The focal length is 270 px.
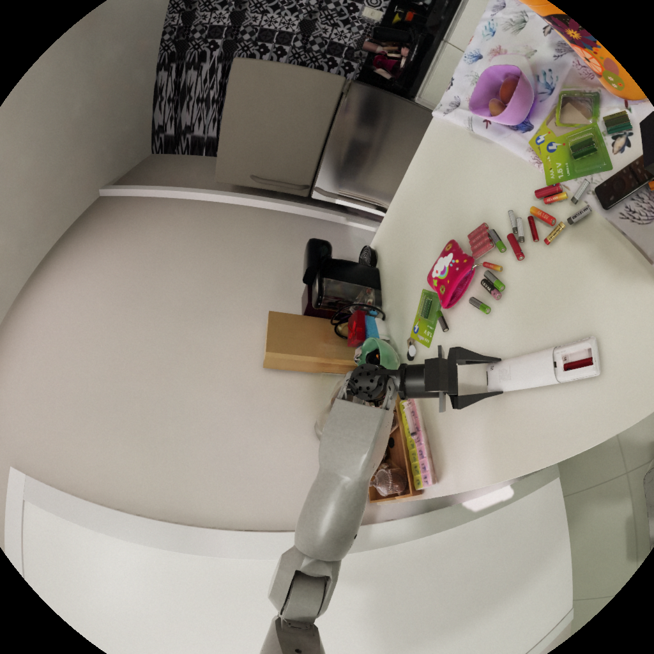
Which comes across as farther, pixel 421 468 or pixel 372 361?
pixel 372 361

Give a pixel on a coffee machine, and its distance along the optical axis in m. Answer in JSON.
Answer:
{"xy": [333, 267], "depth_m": 0.814}

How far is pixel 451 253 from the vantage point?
482mm

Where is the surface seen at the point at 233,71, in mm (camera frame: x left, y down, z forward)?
(414, -1130, 772)

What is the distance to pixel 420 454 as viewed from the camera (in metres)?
0.50

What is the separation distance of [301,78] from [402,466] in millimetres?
1491

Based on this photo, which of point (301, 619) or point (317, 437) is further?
point (317, 437)

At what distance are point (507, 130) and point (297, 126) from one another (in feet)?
3.37

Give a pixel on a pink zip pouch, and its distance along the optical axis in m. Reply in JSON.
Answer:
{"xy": [453, 271], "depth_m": 0.469}

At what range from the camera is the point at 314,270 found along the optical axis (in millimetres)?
814

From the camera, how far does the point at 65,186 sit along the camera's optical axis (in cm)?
76.6

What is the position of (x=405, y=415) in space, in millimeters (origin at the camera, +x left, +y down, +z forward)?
(-180, 204, 586)

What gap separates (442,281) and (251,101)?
1.17 m

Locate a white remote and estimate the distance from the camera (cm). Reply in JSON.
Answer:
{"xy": [500, 380], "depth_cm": 34.8}

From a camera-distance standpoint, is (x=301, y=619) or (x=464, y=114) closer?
(x=301, y=619)

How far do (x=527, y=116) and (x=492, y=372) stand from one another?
469 mm

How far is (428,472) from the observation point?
1.527ft

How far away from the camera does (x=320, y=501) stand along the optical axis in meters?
0.36

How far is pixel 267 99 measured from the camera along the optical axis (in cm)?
91.5

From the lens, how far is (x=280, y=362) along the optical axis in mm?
797
